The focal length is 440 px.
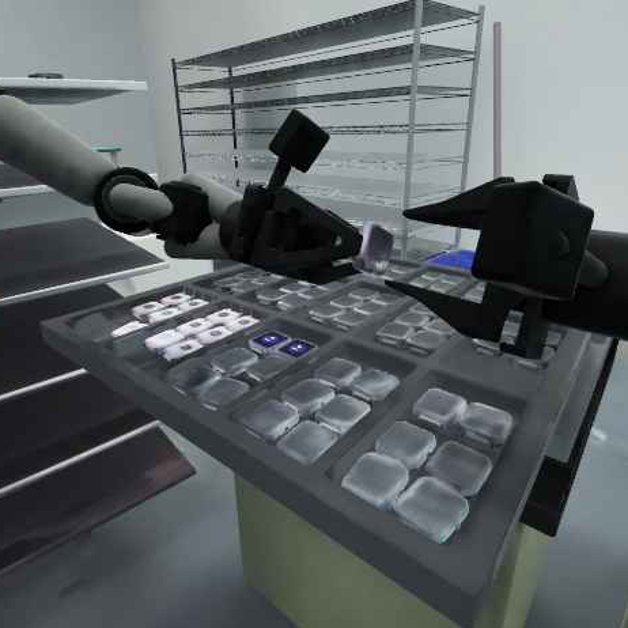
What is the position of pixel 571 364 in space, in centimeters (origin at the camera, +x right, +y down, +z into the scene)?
(25.9, 4.9, 46.4)

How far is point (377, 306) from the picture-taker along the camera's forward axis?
24.58 inches

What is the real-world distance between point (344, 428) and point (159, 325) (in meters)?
0.28

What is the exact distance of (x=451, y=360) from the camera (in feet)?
1.63

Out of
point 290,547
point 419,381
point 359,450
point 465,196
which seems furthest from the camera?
point 290,547

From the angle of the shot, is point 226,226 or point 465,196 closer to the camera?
point 465,196

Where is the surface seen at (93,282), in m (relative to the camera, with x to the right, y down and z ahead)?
(-0.378, -0.056, 0.720)

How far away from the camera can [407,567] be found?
0.26 m

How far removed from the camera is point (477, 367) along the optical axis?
49.2 cm

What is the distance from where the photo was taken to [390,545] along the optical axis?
0.27m

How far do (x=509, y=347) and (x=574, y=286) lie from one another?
2.44 inches

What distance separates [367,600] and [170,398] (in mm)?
505

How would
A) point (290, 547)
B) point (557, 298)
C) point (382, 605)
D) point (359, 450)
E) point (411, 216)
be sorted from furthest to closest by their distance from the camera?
point (290, 547)
point (382, 605)
point (359, 450)
point (411, 216)
point (557, 298)

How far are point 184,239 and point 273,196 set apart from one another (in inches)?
3.87

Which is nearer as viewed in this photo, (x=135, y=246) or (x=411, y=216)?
(x=411, y=216)

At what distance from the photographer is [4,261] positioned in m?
0.82

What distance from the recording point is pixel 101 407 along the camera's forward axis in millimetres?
943

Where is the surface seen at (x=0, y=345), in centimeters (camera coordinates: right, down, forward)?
(-62.3, 6.2, 83.5)

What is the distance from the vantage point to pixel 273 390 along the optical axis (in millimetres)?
415

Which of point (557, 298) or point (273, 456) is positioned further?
point (273, 456)

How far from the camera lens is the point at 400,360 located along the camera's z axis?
0.47m

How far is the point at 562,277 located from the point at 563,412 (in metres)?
0.30

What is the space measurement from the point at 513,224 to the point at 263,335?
386mm
